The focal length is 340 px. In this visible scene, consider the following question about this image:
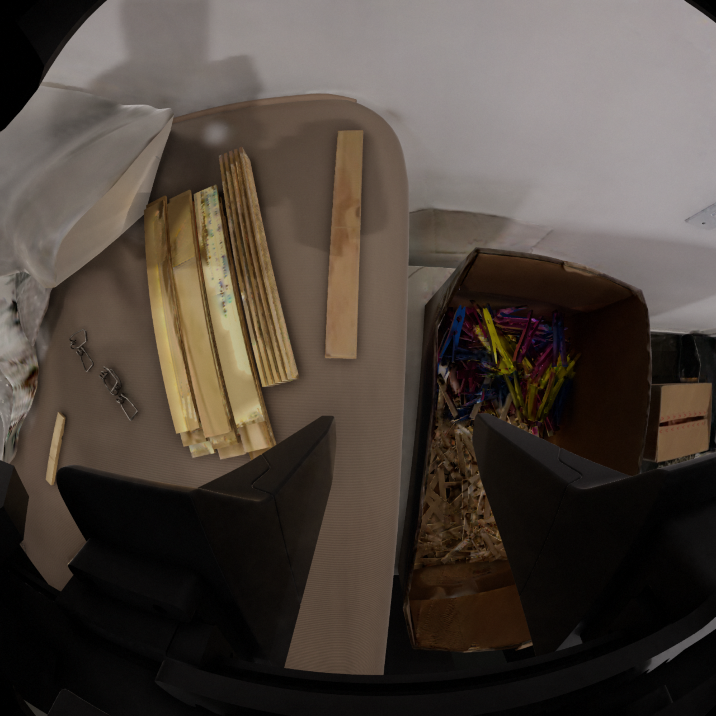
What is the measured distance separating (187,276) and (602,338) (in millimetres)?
514

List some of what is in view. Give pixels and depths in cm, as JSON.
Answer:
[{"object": "dark blue peg", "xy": [559, 334], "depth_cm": 47.3}, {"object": "wooden slat", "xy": [347, 280], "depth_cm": 20.9}]

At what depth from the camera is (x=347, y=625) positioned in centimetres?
19.6

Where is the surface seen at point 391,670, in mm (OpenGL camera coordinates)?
(50, -472, -364)

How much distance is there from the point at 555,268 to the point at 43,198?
446 mm

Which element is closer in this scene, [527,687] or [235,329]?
[527,687]

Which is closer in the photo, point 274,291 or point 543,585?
point 543,585

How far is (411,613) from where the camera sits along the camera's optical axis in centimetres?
38.4

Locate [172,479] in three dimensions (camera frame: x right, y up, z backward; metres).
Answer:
(-0.133, -0.087, -0.210)

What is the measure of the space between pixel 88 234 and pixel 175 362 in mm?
99

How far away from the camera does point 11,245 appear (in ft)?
0.389

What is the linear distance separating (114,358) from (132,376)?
25 millimetres

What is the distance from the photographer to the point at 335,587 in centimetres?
19.8

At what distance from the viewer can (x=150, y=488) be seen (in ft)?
0.111

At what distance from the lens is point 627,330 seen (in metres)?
0.352

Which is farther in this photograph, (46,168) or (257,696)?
(46,168)

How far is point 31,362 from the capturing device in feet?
0.706

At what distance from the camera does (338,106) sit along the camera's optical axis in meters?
0.223
